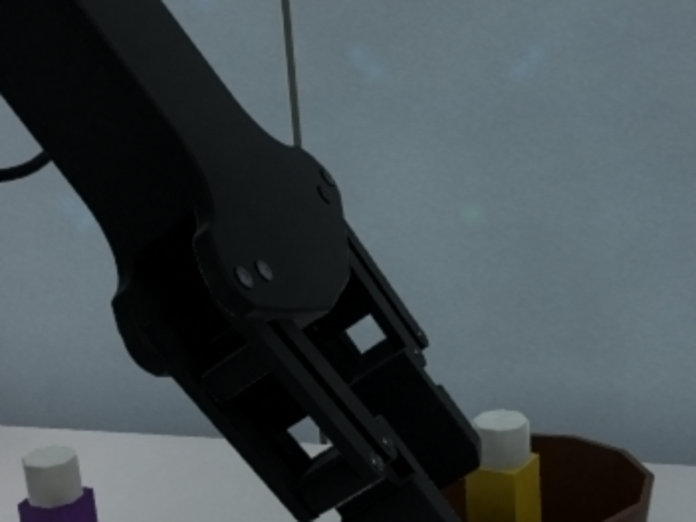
Q: the purple vial at (52, 513) further than 40 inches from cam
(Y/N)
A: N
Q: From the spot at pixel (474, 326), how far is the purple vial at (52, 513)? (Unit: inches) No need to be exact.
A: 9 inches
Q: Which is the more faraway one, the spot at pixel (474, 326) or the spot at pixel (621, 457)?
A: the spot at pixel (474, 326)
Q: The spot at pixel (502, 415) closer than the spot at pixel (425, 497)? (Y/N)
A: N
Q: How far would I have to move to get from the spot at pixel (494, 449) to the spot at pixel (425, 497) in a straight line? (Unit: inches) No need to be exact.
A: 9 inches
